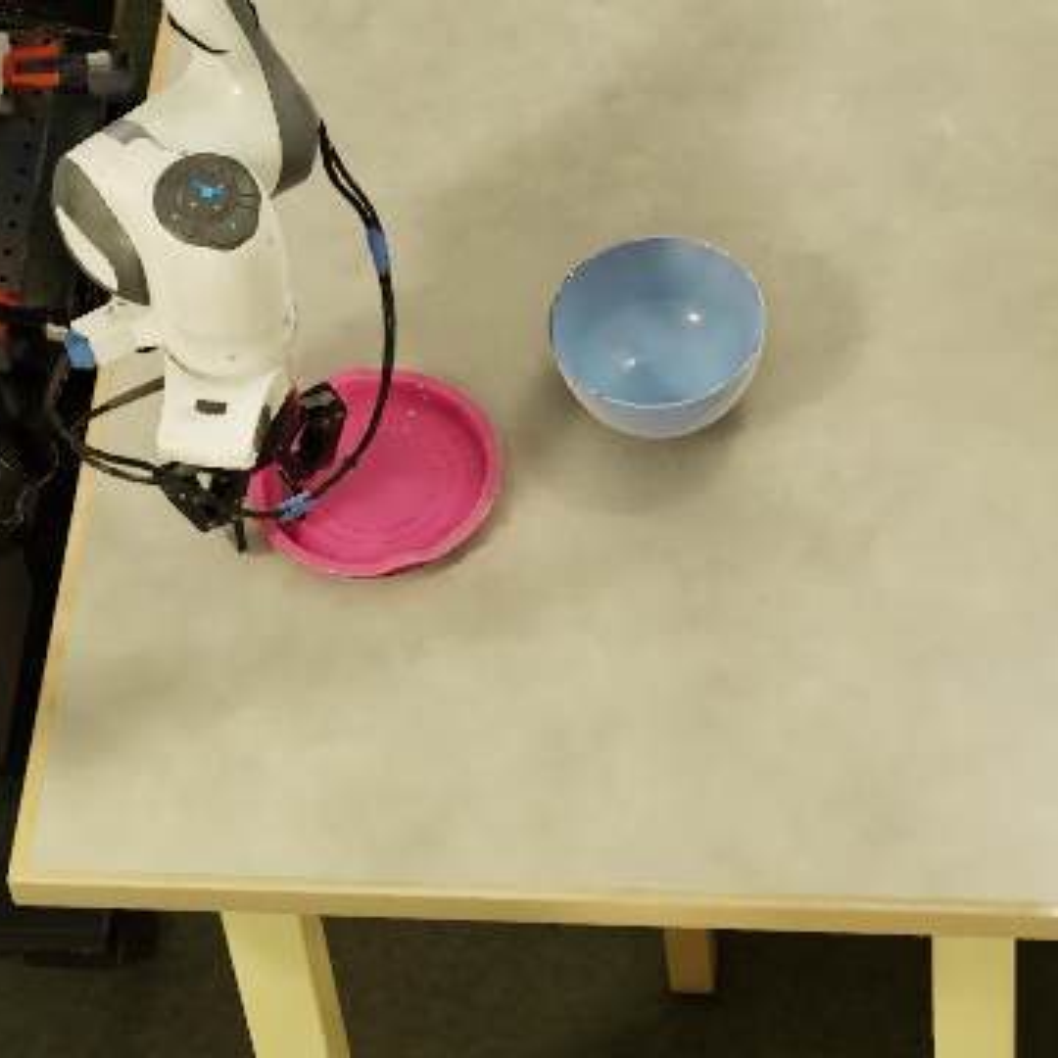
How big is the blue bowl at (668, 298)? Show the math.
Physical span ~ 14.7 cm
Opposite edges: (550, 336), (763, 336)
Span in pixels = 763 - 550 = 213 px
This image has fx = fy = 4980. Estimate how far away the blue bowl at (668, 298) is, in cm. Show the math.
Distance = focal length * physical span / span in pixels = 4980 * 14.7 / 213 = 343.7 cm
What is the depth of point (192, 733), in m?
3.332
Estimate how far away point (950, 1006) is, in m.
3.502
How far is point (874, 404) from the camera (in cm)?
344.7
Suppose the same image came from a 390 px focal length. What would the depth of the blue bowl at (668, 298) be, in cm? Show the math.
Distance = focal length * physical span / span in pixels = 390 * 14.7 / 213 = 26.9 cm
